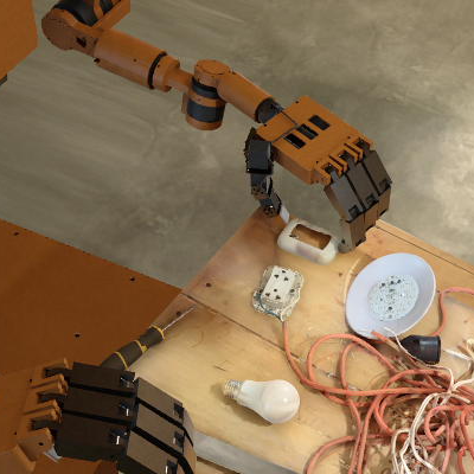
<question>Measure the white outlet cover plate at <328, 255> for me, longest side. Measure in m. Return JSON.</question>
<answer>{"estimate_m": 0.10}</answer>
<question>Please check if the white light bulb at <277, 409>'s width goes beyond 0.02 m. Return JSON.</question>
<answer>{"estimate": true}</answer>
<question>Sanity check: how long is the white light bulb at <277, 409> really, in m? Return JSON.</question>
<answer>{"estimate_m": 0.09}</answer>
<question>What distance is the white outlet cover plate at <328, 255> from the camera at, in m? Return JSON.</question>
<answer>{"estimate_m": 1.44}</answer>
